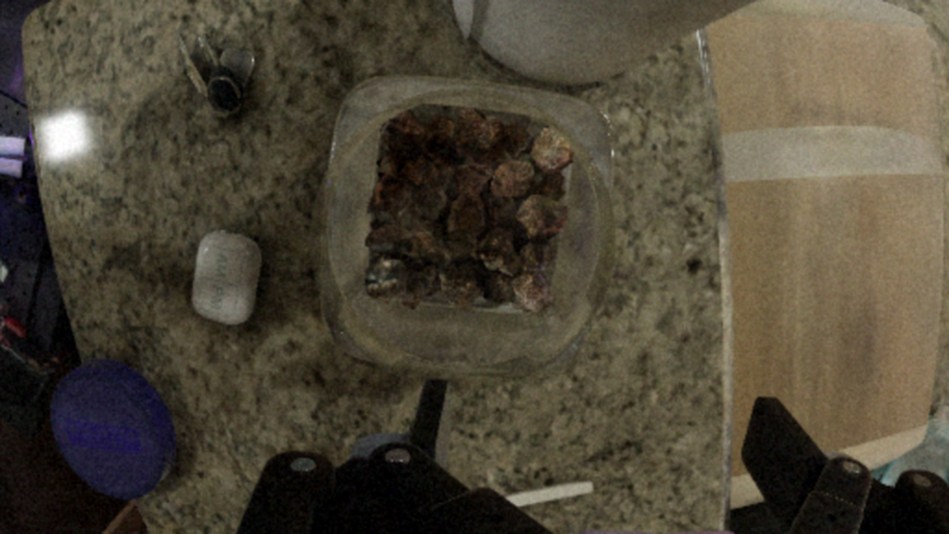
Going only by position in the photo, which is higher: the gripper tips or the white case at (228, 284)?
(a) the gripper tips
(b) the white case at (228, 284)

b

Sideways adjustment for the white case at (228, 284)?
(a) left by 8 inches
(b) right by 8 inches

a

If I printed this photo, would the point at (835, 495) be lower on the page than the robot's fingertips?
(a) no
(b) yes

b

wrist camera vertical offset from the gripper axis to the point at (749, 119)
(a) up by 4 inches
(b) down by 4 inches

a

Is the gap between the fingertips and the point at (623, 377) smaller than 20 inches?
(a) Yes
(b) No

a

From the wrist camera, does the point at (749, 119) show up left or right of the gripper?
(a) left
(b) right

b

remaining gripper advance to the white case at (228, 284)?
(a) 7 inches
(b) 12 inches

a

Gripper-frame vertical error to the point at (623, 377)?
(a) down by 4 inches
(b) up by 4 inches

a

